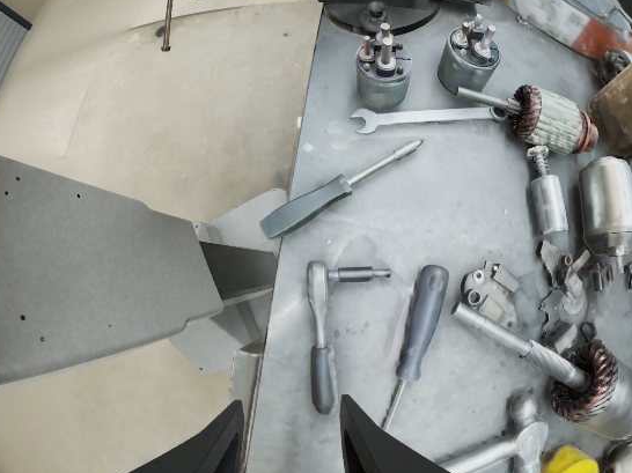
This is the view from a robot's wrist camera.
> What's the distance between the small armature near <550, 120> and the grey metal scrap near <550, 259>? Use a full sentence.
The distance separating the small armature near <550, 120> and the grey metal scrap near <550, 259> is roughly 121 millimeters.
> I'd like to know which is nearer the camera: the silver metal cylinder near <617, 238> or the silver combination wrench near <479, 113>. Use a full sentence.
Of the silver metal cylinder near <617, 238> and the silver combination wrench near <479, 113>, nearest the camera position is the silver metal cylinder.
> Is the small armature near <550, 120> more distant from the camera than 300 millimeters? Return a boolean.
False
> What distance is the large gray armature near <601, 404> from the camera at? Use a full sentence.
The image puts the large gray armature near <601, 404> at a depth of 146 millimeters.
